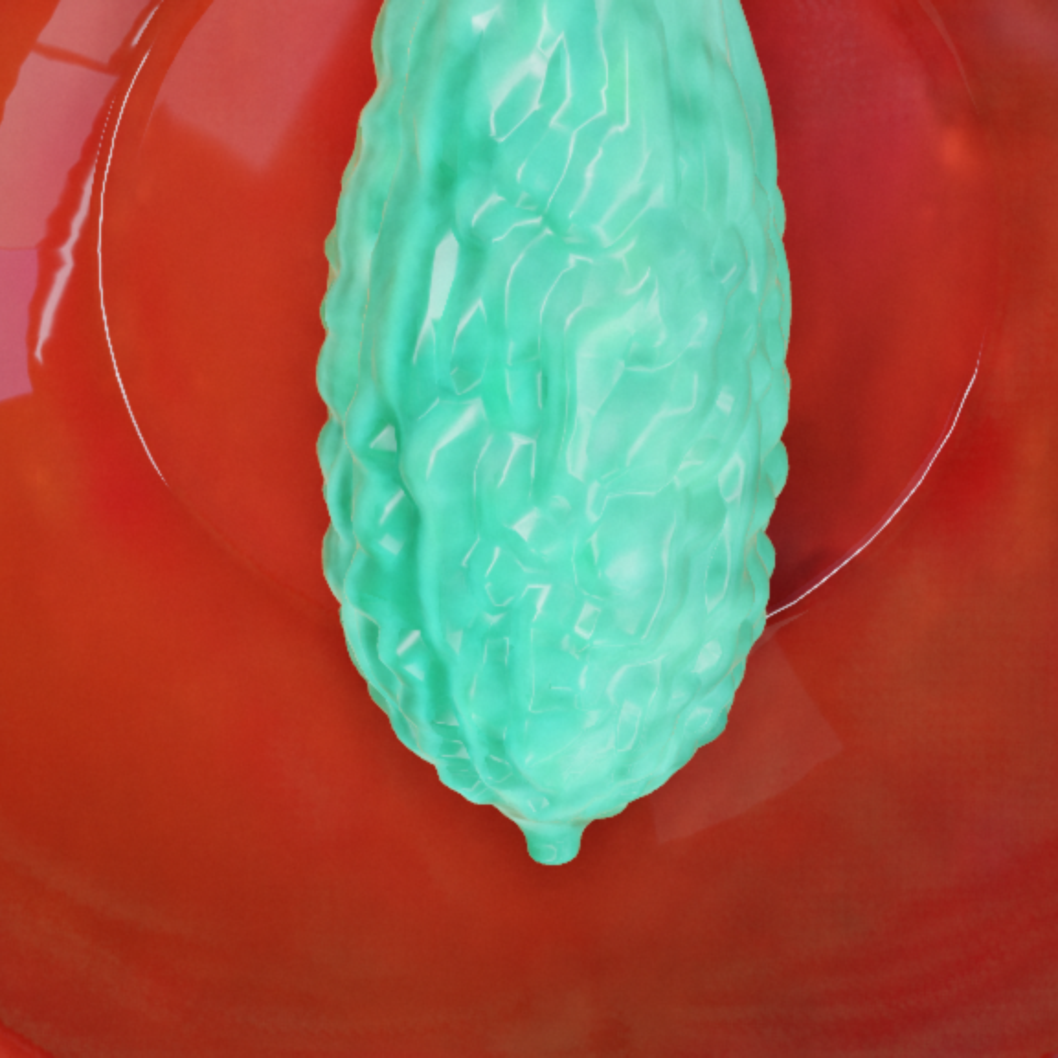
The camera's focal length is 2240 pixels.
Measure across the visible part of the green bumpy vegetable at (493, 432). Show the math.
Actual size ≈ 4.1 cm
Endpoints: (319, 432), (782, 432)
Apparent size = 782 - 319 = 463 px
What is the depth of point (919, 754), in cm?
22.6
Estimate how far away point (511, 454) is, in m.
0.184
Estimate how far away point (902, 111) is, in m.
0.214
